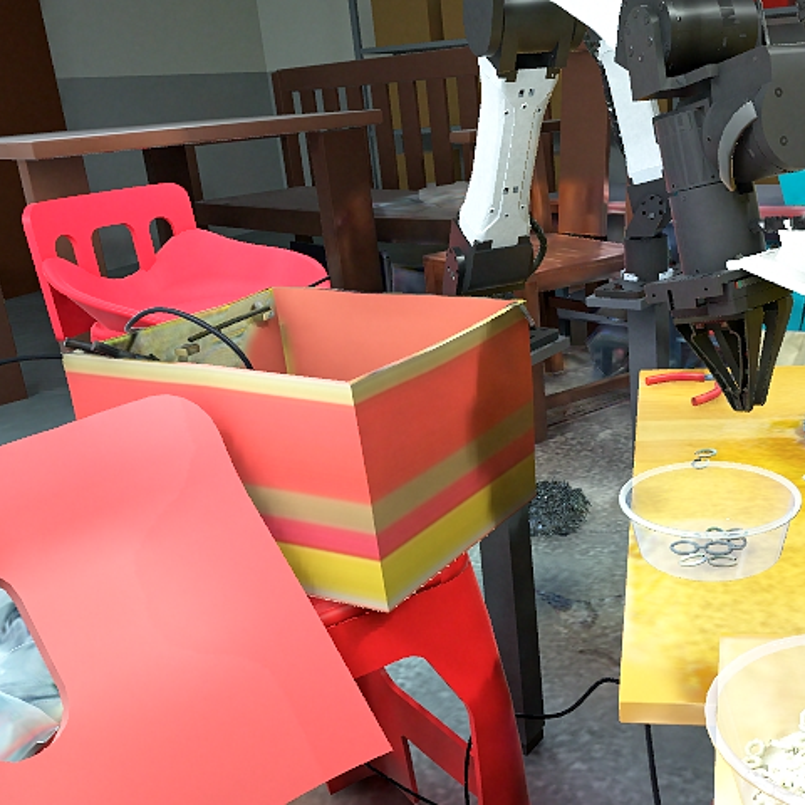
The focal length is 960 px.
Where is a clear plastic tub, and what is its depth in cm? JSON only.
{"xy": [673, 502], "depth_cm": 68.6}
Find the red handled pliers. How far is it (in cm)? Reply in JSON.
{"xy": [705, 398], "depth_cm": 92.6}
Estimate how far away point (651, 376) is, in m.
0.996
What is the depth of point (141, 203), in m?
1.959
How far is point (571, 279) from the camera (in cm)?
218.5
